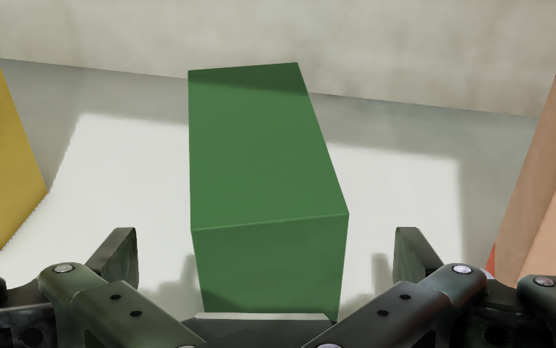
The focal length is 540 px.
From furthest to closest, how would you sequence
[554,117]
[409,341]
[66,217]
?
1. [66,217]
2. [554,117]
3. [409,341]

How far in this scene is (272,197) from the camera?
0.690 feet

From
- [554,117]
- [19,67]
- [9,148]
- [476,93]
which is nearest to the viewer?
[554,117]

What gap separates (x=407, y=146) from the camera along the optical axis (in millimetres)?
367

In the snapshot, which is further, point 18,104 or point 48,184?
point 18,104

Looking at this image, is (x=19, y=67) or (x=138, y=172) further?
(x=19, y=67)

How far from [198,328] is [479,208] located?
0.25 metres

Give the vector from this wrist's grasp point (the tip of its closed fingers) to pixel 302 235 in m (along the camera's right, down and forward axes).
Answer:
(0.014, -0.001, 0.011)

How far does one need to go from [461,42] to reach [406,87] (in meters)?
0.05

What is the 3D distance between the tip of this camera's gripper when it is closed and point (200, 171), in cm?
4.6

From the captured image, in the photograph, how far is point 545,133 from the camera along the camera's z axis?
18.8 cm

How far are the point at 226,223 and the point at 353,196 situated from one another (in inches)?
5.71

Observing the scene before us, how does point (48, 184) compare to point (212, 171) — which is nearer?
point (212, 171)

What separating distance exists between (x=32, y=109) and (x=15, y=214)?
0.13 meters

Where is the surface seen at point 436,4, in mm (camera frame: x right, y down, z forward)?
(105, -112, 358)

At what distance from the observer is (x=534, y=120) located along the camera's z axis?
389mm

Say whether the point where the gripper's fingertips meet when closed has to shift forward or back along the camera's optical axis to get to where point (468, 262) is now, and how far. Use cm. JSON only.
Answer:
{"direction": "forward", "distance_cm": 9.2}

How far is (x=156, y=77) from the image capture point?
17.36 inches

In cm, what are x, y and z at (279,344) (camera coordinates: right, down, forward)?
(0.0, 1.9, 6.1)

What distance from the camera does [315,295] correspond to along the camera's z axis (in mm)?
232

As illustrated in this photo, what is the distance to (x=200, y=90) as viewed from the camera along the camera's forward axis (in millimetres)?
271

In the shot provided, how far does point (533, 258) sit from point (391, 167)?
0.17 metres

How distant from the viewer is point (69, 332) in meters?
0.12

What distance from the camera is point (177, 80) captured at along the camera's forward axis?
437 millimetres

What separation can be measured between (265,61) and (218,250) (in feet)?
0.78

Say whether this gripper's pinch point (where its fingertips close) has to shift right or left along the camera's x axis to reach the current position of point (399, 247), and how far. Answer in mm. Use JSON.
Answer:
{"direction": "right", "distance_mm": 44}

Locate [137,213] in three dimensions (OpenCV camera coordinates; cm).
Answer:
(-8.3, 2.3, 31.9)
